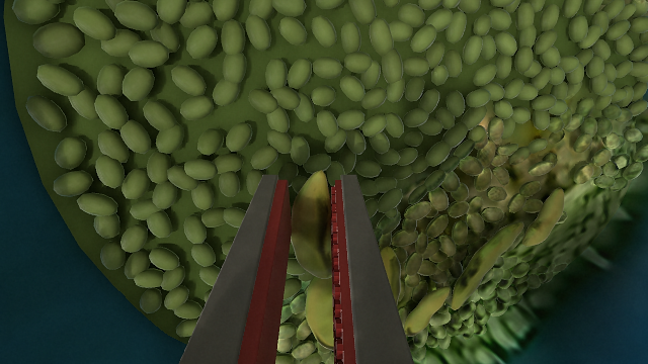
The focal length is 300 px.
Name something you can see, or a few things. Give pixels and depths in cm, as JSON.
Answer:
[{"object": "loose edamame pod", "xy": [542, 226], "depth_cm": 15.7}, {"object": "green edamame pod", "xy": [482, 255], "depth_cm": 15.0}]

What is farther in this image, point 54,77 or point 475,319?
point 475,319

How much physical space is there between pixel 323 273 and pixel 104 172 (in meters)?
0.083

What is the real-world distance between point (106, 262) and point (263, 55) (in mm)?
96

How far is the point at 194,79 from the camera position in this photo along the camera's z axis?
100mm

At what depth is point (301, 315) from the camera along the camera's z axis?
0.155 m

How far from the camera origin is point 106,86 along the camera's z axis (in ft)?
0.319

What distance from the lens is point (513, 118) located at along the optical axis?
0.487 ft

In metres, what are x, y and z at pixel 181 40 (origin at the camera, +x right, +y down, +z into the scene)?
(-0.048, -0.048, 0.103)

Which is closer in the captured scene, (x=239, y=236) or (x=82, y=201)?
(x=239, y=236)

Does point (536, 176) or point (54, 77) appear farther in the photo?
point (536, 176)

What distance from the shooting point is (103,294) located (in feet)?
0.382

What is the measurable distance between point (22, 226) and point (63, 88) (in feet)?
0.153

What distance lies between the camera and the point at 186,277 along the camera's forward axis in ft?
0.420

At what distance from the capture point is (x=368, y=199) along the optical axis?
14.6 cm

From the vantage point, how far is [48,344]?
9.6 cm

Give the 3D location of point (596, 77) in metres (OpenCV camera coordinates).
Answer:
(0.137, -0.053, 0.153)

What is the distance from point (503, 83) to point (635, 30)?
0.077 metres
